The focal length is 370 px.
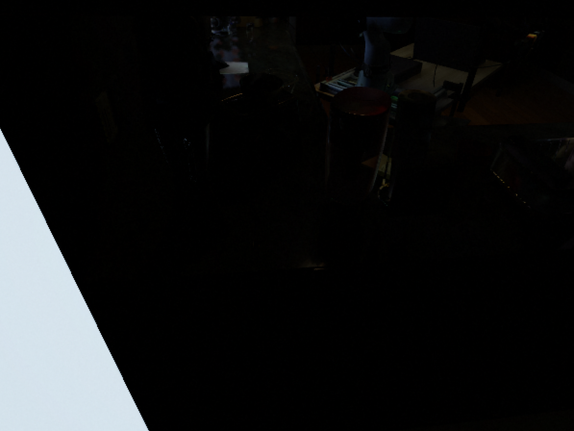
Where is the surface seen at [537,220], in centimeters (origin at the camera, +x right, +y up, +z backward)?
(63.4, -1.1, -92.9)

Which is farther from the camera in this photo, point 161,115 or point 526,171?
point 526,171

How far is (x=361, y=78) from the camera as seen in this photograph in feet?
5.487

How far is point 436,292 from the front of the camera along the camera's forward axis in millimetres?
905

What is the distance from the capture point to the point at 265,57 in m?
1.851

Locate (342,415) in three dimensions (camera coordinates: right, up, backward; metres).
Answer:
(0.191, -0.676, -1.317)

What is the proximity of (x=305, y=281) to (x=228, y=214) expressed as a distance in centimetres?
25.8

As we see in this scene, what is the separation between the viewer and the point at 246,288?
813 mm

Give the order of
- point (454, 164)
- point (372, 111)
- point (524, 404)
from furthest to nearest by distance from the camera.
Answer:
point (524, 404) > point (372, 111) > point (454, 164)

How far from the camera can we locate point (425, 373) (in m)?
1.183

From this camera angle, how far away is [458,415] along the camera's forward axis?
144.1 centimetres

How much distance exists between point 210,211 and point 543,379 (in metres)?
1.303

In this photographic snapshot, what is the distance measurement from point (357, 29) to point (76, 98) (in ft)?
2.984

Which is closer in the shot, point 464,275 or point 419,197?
point 419,197

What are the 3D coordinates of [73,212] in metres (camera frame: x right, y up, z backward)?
(-0.414, 0.009, -0.712)

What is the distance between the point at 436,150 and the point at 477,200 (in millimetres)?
259

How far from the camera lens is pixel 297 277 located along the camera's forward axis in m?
0.825

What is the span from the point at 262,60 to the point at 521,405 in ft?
6.084

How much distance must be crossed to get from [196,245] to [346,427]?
3.249 ft

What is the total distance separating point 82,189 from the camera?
0.750 meters

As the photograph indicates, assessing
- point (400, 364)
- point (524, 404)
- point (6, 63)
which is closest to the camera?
point (6, 63)

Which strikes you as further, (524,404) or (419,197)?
(524,404)

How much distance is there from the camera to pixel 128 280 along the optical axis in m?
0.753
